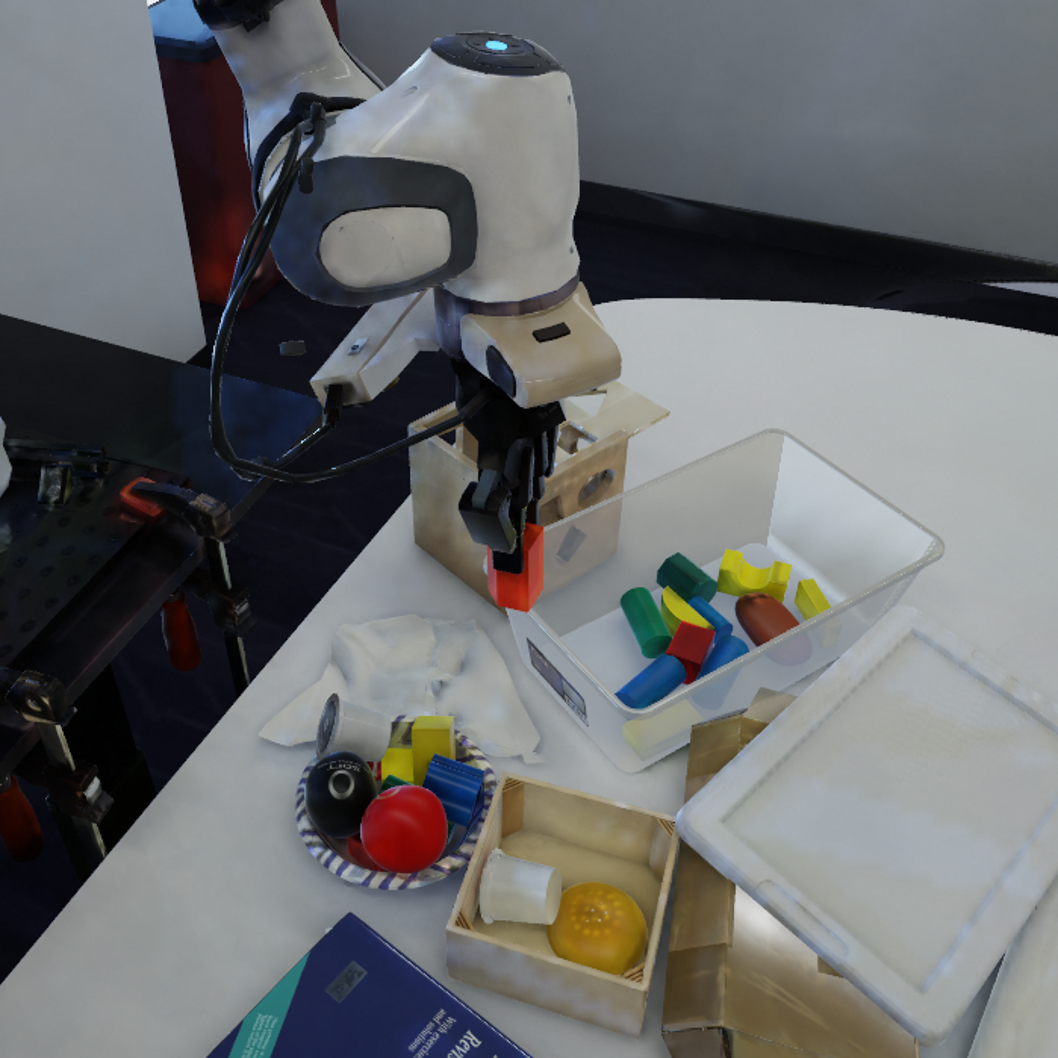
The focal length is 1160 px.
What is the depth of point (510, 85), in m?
0.587
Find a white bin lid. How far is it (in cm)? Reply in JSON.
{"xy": [878, 802], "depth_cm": 83.2}
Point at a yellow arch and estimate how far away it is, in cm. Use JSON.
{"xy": [734, 563], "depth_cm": 105.5}
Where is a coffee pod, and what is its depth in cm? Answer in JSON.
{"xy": [521, 883], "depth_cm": 79.3}
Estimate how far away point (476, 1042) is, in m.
0.712
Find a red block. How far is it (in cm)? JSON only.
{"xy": [529, 581], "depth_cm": 82.2}
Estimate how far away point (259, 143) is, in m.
0.668
